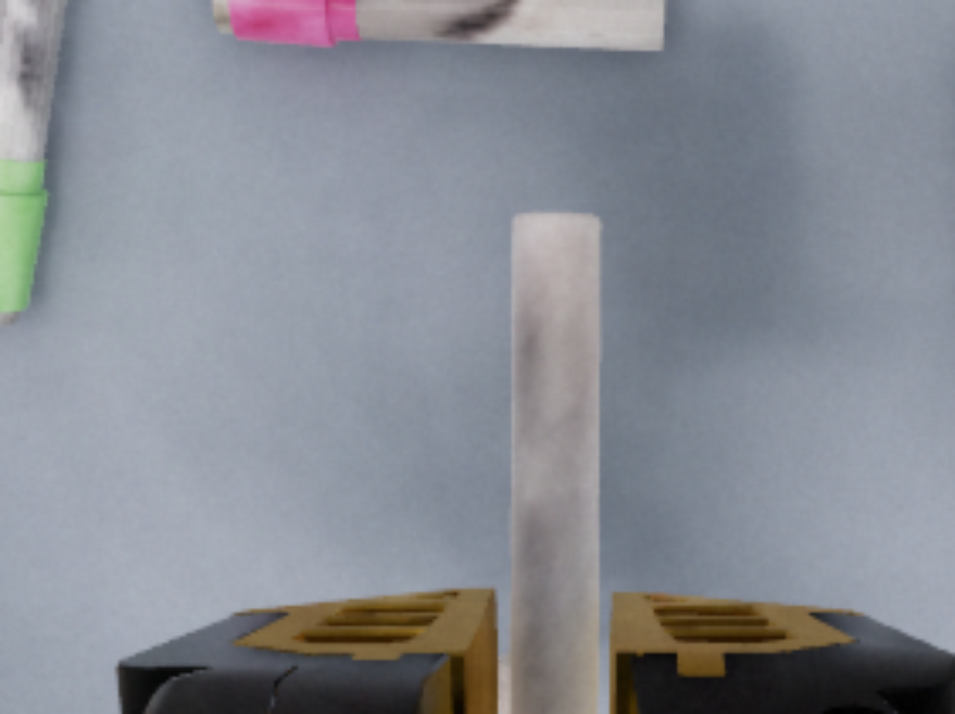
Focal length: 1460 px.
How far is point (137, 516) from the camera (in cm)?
35.3
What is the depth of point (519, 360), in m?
0.17
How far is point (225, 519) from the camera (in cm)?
35.2
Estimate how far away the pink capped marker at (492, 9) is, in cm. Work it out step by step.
Actual size ≈ 6.6 cm
Edges: (355, 5), (663, 16)
Size in the image = sqrt((663 - 355)^2 + (16 - 5)^2) = 308 px
Distance = focal length * actual size / size in the image = 1460 * 6.6 / 308 = 31.3 cm
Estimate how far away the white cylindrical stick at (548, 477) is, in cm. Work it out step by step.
Actual size ≈ 1.0 cm
Edges: (512, 477), (599, 477)
Size in the image = 599 - 512 = 87 px
Distance = focal length * actual size / size in the image = 1460 * 1.0 / 87 = 16.8 cm
